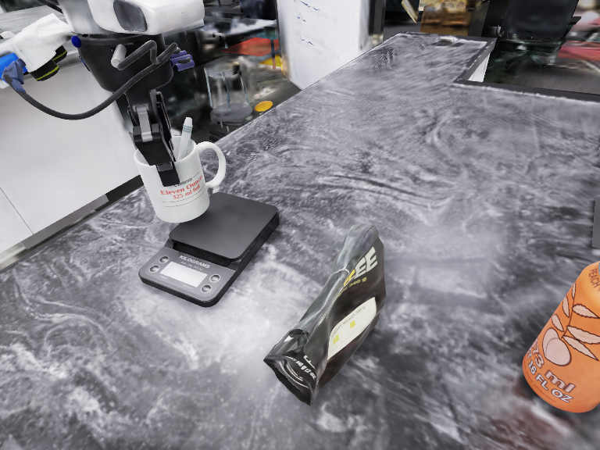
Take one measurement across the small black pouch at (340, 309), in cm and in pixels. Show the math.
Physical size ≈ 17.7 cm
Edge pixels: (288, 389), (383, 245)
Size in pixels = sqrt((383 - 288)^2 + (389 - 245)^2) = 173 px
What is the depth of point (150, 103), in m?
0.36
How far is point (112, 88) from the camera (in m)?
0.35
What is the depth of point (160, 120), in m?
0.40
